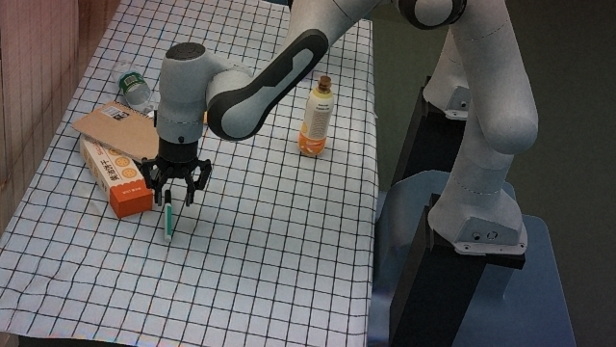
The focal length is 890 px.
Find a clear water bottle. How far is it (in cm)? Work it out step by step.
Position in the image: (140, 99)
Edges: (123, 94), (144, 80)
Size in pixels = √((144 - 123)² + (94 - 80)²) = 25 px
Actual size ≈ 5.9 cm
Distance = focal length · actual size / size in pixels = 890 · 5.9 / 25 = 210.0 cm
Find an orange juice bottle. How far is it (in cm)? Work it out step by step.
Position in the image: (322, 94)
Edges: (309, 155), (326, 76)
Size in pixels = √((326 - 309)² + (155 - 76)²) = 81 px
Actual size ≈ 19.7 cm
Distance = focal length · actual size / size in pixels = 890 · 19.7 / 81 = 216.5 cm
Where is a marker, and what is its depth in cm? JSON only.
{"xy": [168, 218], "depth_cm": 185.4}
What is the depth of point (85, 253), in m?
1.76
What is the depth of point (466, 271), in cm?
198.3
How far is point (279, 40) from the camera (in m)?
2.49
